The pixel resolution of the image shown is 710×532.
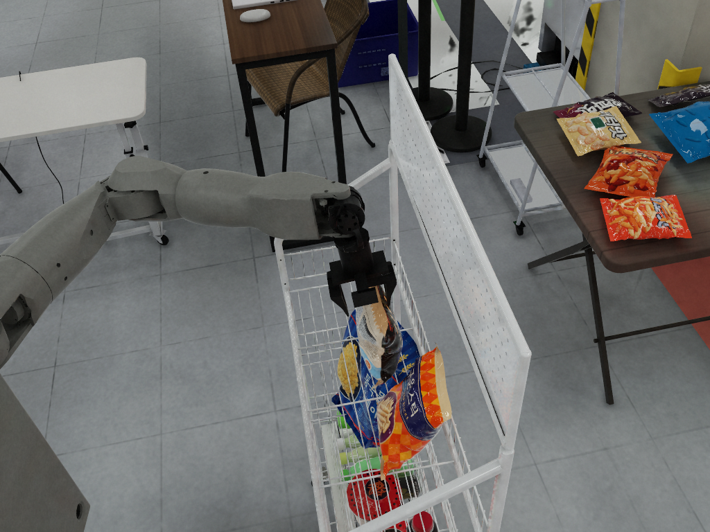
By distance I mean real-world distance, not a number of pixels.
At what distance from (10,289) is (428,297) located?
185.4cm

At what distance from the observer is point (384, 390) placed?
1469mm

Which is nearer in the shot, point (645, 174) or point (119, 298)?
point (645, 174)

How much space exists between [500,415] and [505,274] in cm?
196.9

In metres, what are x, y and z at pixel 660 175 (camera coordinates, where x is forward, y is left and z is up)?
(2.098, -0.901, 0.267)

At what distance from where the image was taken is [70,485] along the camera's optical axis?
1142 mm

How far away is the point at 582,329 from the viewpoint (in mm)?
2615

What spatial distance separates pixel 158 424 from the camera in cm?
243.5

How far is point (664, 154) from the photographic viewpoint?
2079 mm

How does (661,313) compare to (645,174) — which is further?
(661,313)

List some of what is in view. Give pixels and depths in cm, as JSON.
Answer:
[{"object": "orange snack bag", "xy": [399, 431], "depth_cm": 122.3}, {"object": "rolling rack", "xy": [540, 90], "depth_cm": 291.8}, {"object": "white table", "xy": [109, 95], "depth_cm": 264.9}, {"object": "snack rack", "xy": [515, 382], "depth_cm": 80.9}, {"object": "folding table", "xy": [636, 184], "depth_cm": 197.0}]

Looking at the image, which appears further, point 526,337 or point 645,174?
point 526,337

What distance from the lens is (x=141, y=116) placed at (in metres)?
2.554

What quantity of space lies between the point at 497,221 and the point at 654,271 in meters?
0.659

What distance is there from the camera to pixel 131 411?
8.139 feet

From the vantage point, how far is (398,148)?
131.3 centimetres

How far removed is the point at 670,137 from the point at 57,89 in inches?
85.46

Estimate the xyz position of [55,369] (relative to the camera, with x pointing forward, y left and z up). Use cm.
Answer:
(263.3, 110.7, -38.4)
